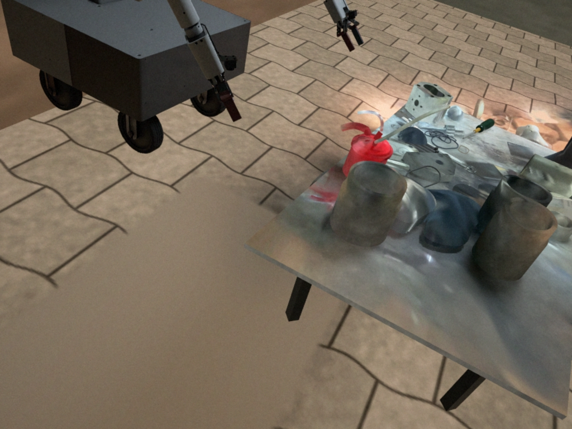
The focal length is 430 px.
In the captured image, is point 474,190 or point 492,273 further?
point 474,190

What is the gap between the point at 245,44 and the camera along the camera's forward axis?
1.59 metres

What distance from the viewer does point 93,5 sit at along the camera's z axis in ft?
4.54

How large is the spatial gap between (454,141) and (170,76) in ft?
2.88

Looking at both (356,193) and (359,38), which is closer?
(356,193)

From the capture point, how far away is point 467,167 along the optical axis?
3.925 feet

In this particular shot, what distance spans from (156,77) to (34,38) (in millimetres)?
432

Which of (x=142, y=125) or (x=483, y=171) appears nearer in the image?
(x=483, y=171)

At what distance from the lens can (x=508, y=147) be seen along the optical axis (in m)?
1.35

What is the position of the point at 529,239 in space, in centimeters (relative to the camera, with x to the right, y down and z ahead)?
(45.9, 4.7, 82.0)

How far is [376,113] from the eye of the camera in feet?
3.31

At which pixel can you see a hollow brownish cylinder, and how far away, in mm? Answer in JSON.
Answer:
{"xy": [516, 240], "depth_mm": 832}

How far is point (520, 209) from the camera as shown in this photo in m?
0.89

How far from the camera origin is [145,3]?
1488 mm

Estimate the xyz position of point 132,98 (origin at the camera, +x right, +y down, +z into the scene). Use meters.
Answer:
(-0.442, -0.336, 1.251)

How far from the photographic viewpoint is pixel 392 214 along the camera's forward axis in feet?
2.74

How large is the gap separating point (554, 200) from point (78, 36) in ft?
4.48

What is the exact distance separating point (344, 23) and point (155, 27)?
0.63 meters
